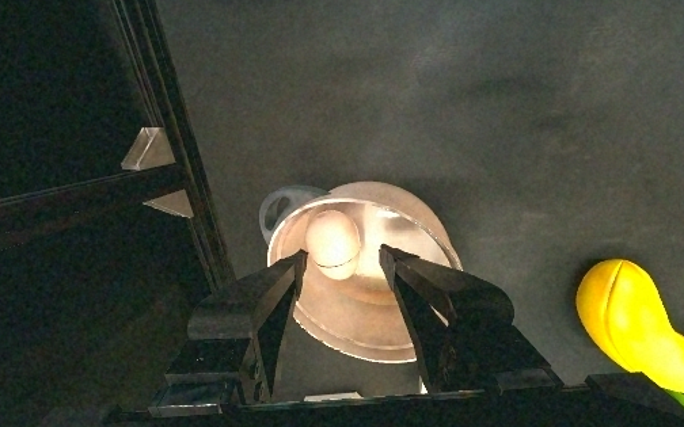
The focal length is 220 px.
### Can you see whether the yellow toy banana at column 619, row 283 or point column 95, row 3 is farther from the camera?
point column 95, row 3

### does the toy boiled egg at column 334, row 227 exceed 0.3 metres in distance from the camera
no

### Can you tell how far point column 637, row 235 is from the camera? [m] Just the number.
0.122

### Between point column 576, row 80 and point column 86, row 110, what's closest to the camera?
point column 576, row 80

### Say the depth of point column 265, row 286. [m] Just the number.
0.085

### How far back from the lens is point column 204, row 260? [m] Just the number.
0.229

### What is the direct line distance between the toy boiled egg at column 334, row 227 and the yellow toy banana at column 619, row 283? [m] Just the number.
0.153

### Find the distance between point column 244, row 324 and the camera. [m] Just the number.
0.067

